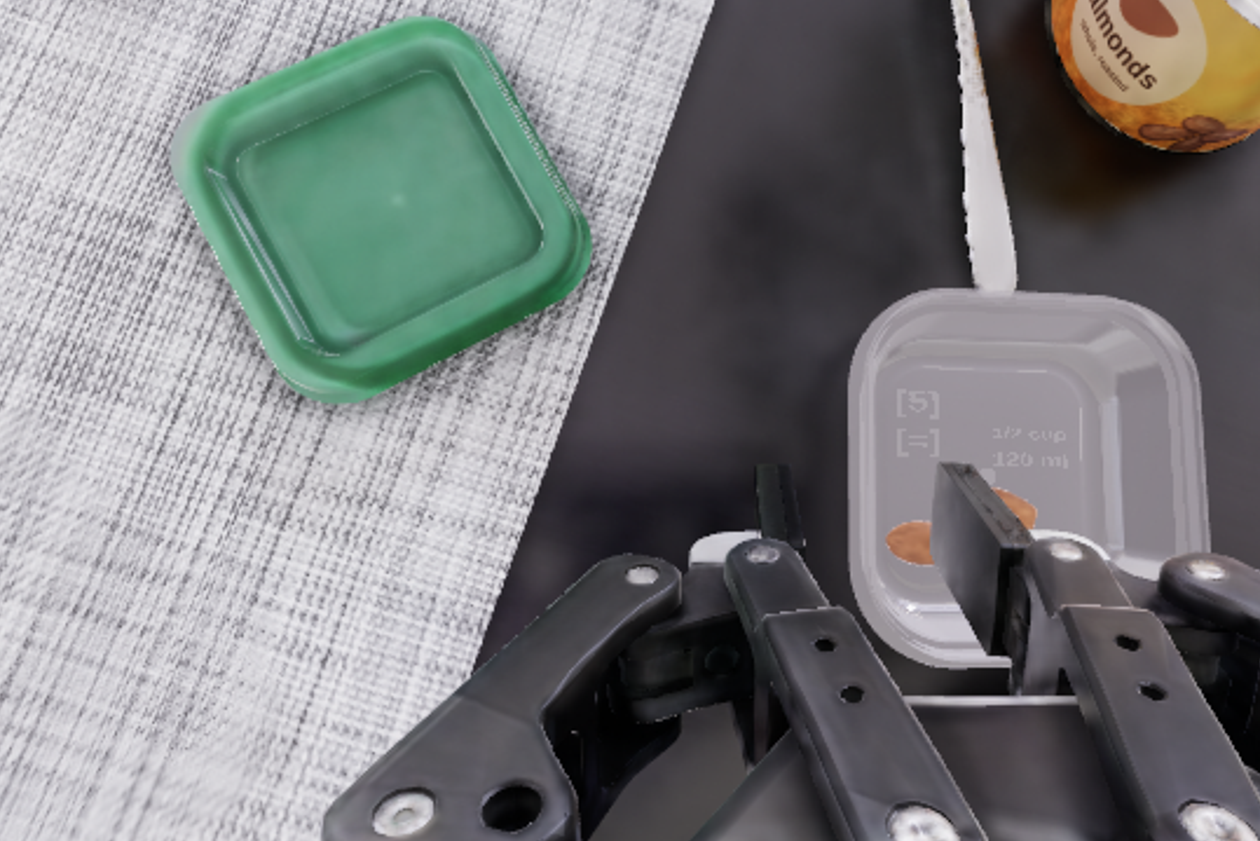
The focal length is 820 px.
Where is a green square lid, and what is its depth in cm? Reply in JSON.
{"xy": [357, 158], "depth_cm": 21.9}
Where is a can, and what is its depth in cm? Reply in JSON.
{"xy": [1176, 29], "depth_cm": 21.0}
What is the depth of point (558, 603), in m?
0.111
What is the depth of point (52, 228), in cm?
21.0
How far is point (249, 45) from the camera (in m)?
0.223
